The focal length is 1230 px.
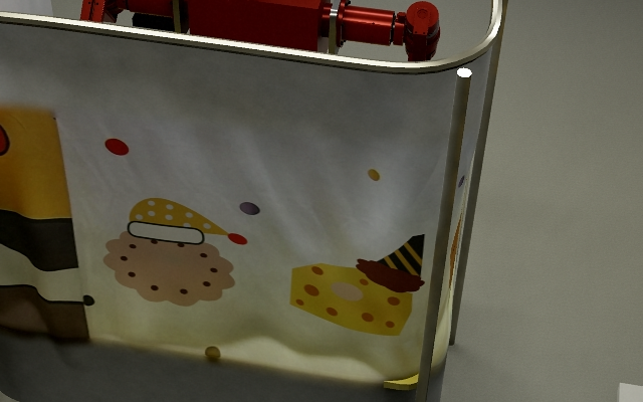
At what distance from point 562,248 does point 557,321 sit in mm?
307

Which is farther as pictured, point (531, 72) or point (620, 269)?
point (531, 72)

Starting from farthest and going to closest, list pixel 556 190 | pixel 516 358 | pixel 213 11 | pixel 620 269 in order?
pixel 556 190, pixel 620 269, pixel 516 358, pixel 213 11

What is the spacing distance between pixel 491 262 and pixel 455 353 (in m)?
0.392

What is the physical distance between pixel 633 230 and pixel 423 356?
1697 millimetres

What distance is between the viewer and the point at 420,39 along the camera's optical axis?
108.65 inches

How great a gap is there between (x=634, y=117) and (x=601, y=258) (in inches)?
28.87

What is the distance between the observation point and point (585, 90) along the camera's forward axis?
4521mm

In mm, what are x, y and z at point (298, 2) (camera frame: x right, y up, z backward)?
(-51, 446, -2757)

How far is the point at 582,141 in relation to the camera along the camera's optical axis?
14.188ft

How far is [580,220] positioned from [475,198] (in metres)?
0.935

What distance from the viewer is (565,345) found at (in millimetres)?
3675

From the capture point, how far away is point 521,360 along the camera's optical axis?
3.631m

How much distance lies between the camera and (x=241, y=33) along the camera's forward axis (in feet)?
9.284

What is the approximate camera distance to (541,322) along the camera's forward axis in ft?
12.257

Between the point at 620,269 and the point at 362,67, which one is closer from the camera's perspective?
the point at 362,67

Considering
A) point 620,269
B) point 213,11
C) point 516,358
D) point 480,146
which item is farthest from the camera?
point 620,269

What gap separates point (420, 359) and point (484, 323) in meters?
1.195

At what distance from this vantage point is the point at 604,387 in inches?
140.44

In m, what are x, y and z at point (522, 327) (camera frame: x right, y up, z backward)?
(0.611, -0.382, -3.720)

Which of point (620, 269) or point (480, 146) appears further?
point (620, 269)

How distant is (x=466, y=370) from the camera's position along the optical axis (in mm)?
3600

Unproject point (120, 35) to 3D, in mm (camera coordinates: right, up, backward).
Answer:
(-343, 282, -2091)
